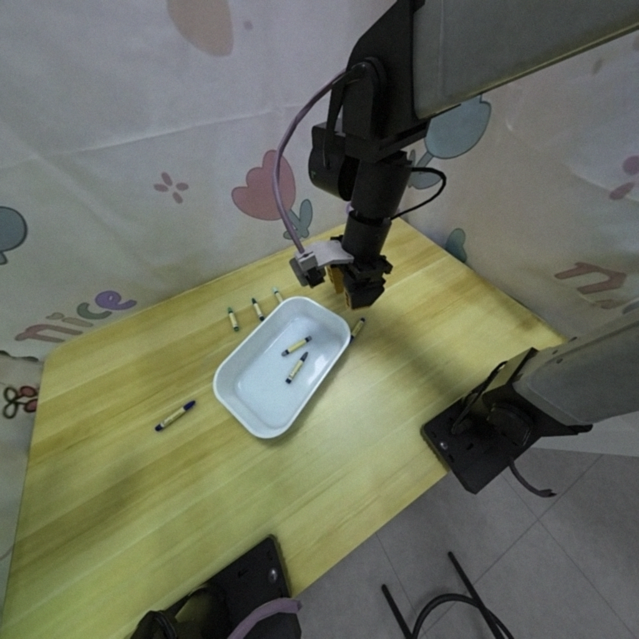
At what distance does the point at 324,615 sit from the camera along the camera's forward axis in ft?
2.27

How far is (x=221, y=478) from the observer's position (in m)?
0.31

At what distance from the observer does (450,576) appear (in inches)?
28.30

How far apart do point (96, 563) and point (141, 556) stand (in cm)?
6.4

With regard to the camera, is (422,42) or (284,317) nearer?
(422,42)

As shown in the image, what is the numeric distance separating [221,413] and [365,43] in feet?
1.57

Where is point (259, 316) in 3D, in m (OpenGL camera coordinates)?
(-0.139, 0.007, -0.449)

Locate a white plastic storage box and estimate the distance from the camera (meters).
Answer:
[254, 391], 0.372 meters

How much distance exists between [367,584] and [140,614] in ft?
2.88

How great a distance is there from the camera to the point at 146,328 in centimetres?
46.2

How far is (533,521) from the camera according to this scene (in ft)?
2.55

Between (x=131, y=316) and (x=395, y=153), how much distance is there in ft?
2.10

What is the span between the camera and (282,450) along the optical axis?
0.33 m

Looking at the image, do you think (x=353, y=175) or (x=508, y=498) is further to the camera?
(x=508, y=498)

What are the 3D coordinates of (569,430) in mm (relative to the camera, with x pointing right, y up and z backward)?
(238, -106, -183)

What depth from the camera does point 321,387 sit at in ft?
1.22

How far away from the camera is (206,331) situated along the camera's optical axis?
449 mm

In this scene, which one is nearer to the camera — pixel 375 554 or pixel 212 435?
pixel 212 435
